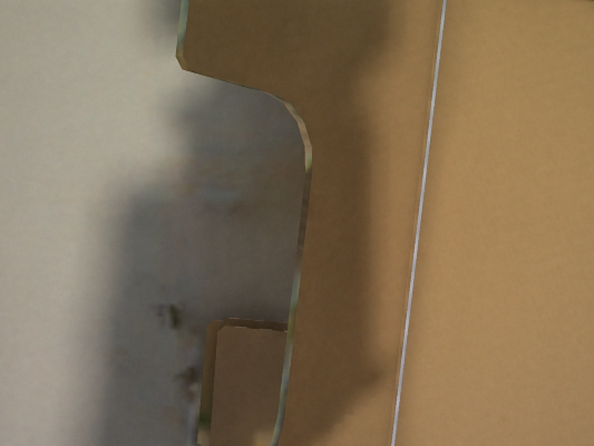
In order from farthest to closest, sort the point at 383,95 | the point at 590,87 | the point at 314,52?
1. the point at 590,87
2. the point at 383,95
3. the point at 314,52

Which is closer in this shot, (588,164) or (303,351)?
(303,351)

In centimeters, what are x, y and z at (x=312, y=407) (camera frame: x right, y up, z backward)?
(0.5, -6.2, -27.4)

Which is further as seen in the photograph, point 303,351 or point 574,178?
point 574,178

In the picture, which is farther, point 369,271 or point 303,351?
point 369,271

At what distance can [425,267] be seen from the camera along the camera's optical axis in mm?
315

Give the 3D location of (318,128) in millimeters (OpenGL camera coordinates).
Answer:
(7, 30, -260)

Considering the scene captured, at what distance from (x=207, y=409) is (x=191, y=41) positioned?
217 millimetres

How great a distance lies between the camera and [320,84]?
0.849 ft

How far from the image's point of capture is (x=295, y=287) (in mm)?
262

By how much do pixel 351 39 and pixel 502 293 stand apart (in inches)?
4.55

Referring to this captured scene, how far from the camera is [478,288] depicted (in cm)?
31.4

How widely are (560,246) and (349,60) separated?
0.369 feet

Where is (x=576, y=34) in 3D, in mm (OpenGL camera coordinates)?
(107, 72, -310)

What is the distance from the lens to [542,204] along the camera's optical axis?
1.022 ft

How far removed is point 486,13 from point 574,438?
16.7 cm

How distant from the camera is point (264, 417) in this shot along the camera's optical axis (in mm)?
364

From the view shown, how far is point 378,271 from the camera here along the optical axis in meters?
0.297

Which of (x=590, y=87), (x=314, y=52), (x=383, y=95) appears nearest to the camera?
(x=314, y=52)

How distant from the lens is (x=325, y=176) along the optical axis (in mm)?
266

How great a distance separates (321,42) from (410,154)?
0.224ft

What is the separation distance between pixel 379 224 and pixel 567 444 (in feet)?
0.373

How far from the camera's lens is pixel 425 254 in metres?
0.315
